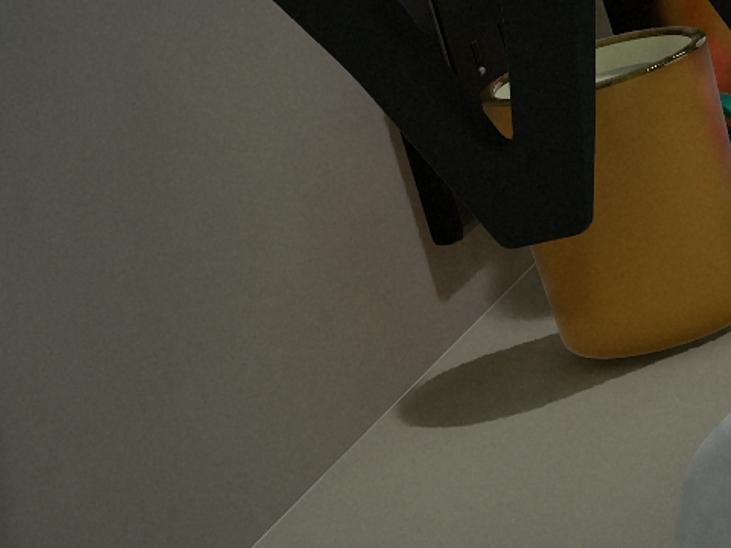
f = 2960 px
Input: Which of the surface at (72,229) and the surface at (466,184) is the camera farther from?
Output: surface at (72,229)
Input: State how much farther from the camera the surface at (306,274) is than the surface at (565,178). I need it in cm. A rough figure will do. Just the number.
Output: 24
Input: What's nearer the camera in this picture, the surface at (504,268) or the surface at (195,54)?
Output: surface at (195,54)
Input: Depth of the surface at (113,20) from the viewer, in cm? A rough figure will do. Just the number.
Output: 59
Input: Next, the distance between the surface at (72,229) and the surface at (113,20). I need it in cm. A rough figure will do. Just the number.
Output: 5
